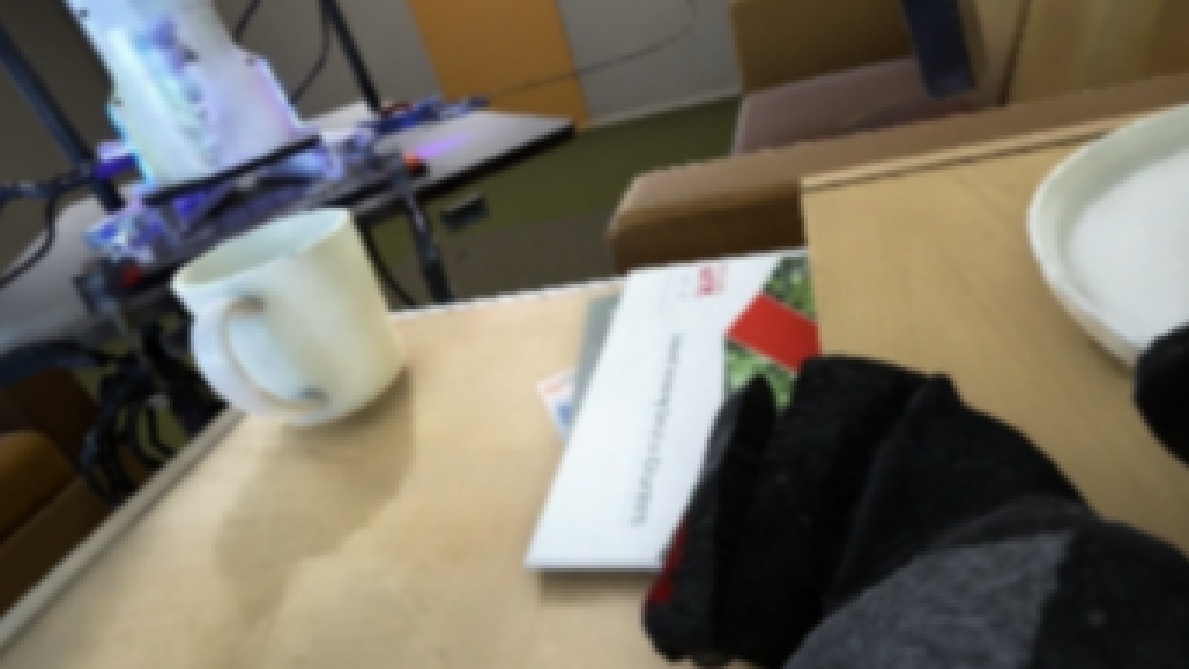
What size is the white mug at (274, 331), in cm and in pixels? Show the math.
True size ≈ 10.2 cm
Opposite edges: (197, 363), (381, 289)
Apparent size = √((381 - 197)² + (363 - 289)²) = 198 px
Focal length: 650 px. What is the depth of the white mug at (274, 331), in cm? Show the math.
Distance = focal length · true size / apparent size = 650 · 10.2 / 198 = 33.5 cm
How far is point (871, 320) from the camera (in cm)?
24.8
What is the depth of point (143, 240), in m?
0.59
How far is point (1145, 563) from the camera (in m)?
0.10
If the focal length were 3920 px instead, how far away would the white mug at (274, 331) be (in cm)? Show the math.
Distance = focal length · true size / apparent size = 3920 · 10.2 / 198 = 201.9 cm
